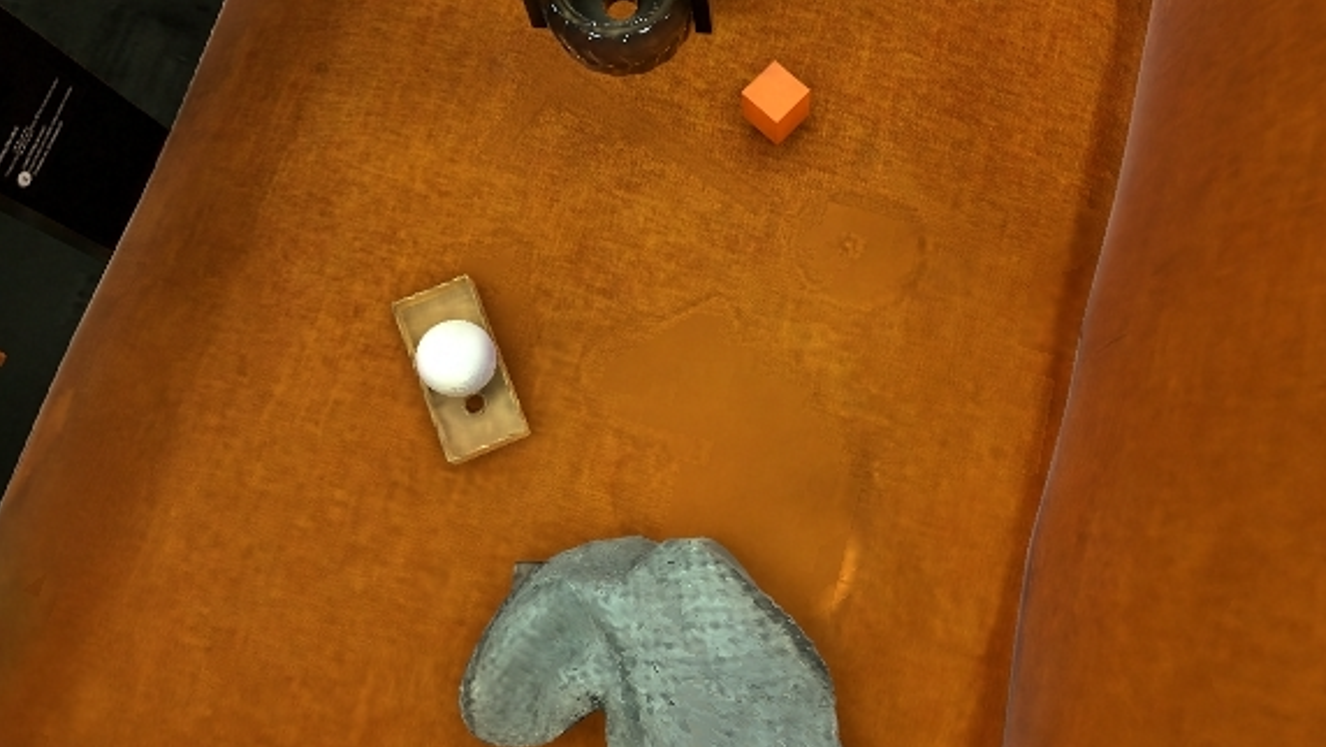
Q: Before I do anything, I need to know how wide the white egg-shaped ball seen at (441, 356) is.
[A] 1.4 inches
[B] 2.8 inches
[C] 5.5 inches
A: [A]
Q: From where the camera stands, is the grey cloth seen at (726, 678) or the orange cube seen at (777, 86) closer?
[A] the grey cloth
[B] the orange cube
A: [A]
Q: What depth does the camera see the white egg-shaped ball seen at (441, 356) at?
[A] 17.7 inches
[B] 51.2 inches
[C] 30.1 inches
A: [A]
